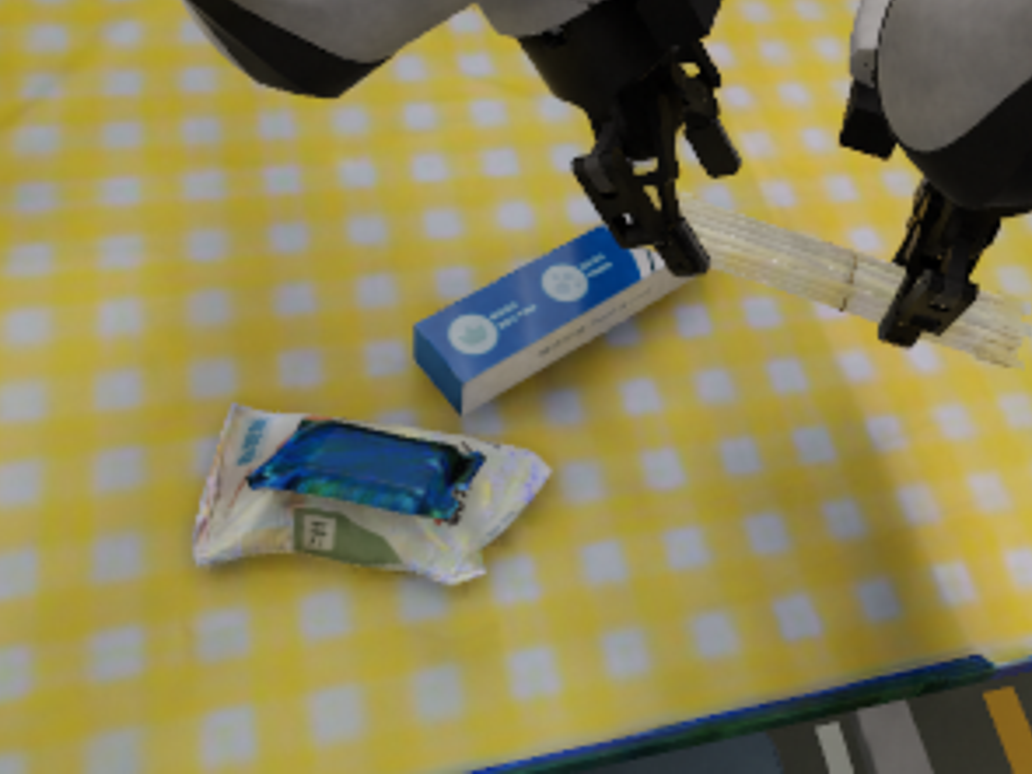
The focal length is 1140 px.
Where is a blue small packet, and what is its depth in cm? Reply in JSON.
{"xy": [421, 467], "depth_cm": 63.0}
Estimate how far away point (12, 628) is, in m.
0.59
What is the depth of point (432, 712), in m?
0.61
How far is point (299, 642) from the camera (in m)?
0.62
